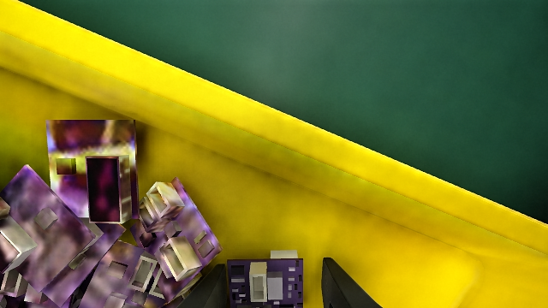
**Question:** Who's closer to the camera, pixel [506, 291] or the circuit board at pixel [98, 190]?
A) the circuit board at pixel [98, 190]
B) pixel [506, 291]
**Answer:** A

**Question:** I want to know how far the circuit board at pixel [98, 190] is from pixel [533, 114].
A) 61 mm
B) 133 mm
C) 198 mm
D) 90 mm
**Answer:** B

**Question:** Between pixel [304, 305] and pixel [77, 276], which is nearer the lens?
A) pixel [304, 305]
B) pixel [77, 276]
**Answer:** B

